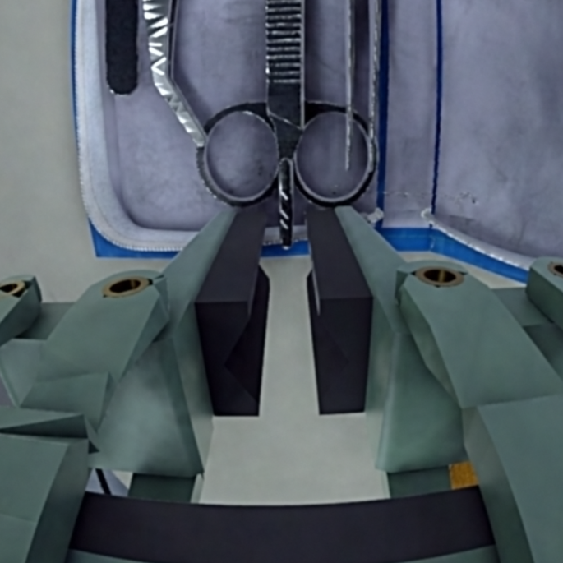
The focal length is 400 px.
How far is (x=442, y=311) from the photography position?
0.037 meters

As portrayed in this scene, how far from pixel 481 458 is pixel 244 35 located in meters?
0.098

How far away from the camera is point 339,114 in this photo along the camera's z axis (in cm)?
9.4

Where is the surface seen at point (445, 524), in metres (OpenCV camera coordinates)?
(0.010, 0.016, 0.021)

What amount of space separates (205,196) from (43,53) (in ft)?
0.219

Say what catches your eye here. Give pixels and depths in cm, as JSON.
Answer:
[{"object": "scissors", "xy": [265, 195], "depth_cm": 10.0}]

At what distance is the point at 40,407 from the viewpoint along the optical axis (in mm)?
29

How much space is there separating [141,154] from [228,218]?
0.032 meters

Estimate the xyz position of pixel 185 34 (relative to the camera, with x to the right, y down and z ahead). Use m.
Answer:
(-0.024, -0.061, 0.085)

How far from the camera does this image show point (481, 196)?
9.3 centimetres

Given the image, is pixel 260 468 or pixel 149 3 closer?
pixel 149 3

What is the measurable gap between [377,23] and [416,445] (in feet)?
0.281

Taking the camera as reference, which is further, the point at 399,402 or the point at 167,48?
the point at 167,48

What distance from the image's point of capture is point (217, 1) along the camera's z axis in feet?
0.267

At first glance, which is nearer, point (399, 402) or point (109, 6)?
point (399, 402)

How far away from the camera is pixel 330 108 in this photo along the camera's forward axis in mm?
90

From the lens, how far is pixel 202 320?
56 millimetres

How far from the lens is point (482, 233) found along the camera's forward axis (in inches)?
3.78
